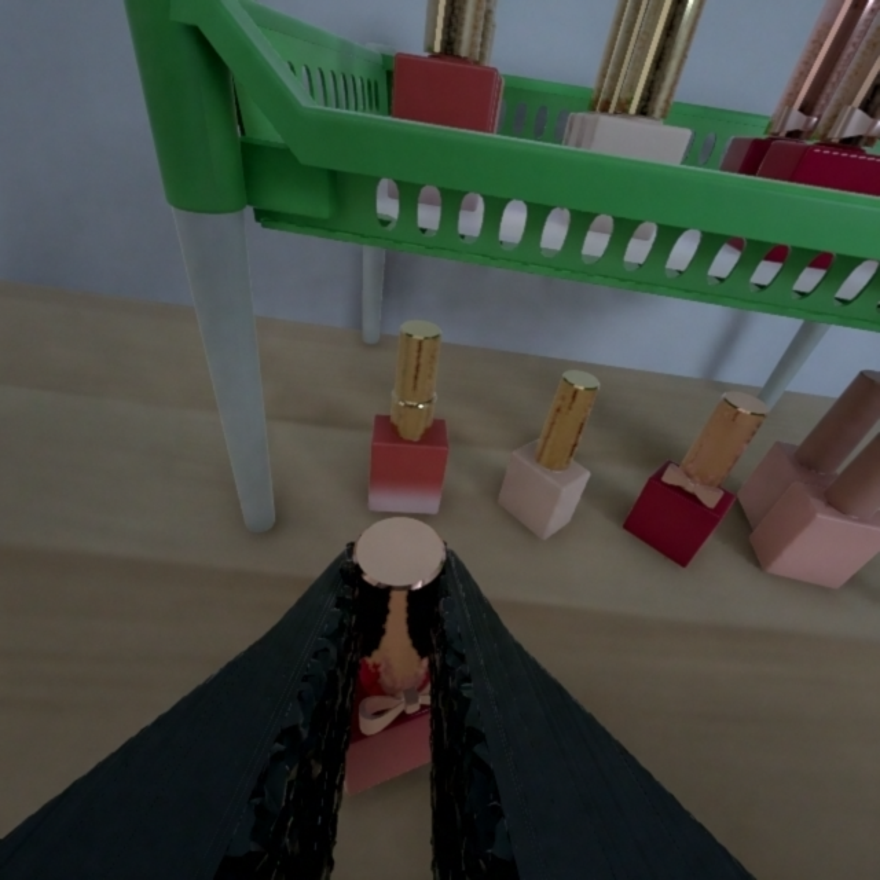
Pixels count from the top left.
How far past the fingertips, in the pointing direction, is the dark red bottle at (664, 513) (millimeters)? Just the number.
81

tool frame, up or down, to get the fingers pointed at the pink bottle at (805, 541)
down

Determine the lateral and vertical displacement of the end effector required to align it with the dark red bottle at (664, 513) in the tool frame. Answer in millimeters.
108 to the right, 51 down

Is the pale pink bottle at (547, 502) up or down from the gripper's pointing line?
down

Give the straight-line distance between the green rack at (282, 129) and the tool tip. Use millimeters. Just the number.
95

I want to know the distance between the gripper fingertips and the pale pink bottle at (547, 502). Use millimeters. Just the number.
108

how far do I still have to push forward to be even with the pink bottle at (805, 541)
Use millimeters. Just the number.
69

